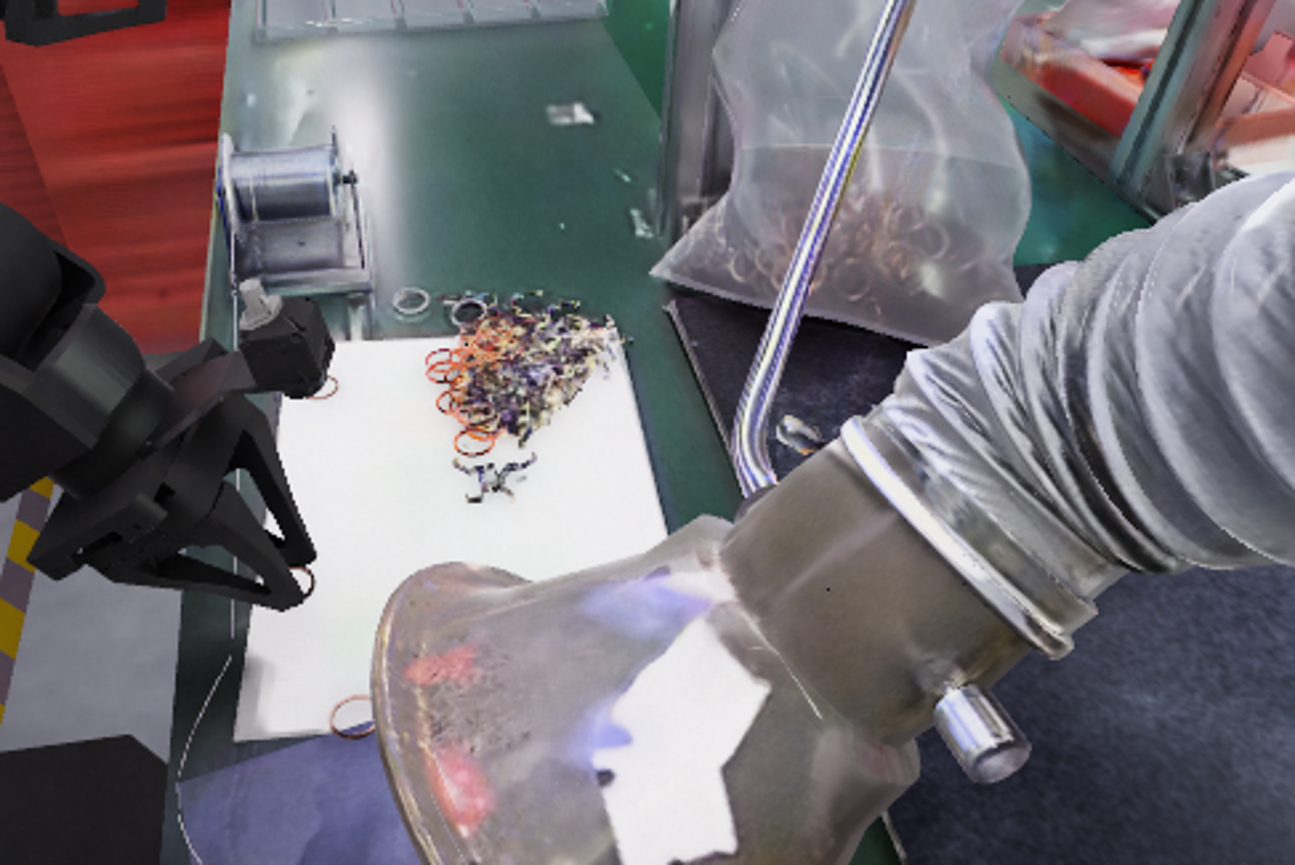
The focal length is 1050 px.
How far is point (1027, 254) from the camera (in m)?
0.76
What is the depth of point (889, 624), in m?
0.28
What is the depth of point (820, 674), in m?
0.29
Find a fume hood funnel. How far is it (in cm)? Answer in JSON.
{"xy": [655, 794], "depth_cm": 28.2}
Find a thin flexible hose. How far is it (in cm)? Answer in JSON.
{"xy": [772, 355], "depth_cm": 44.2}
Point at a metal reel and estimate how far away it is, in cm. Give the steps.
Position in the image: (269, 192)
Endpoints: (223, 223), (364, 208)
Size in pixels = √((364 − 223)² + (223 − 208)²) = 142 px
True size ≈ 9.5 cm
Distance = focal length × true size / size in pixels = 1050 × 9.5 / 142 = 70.2 cm
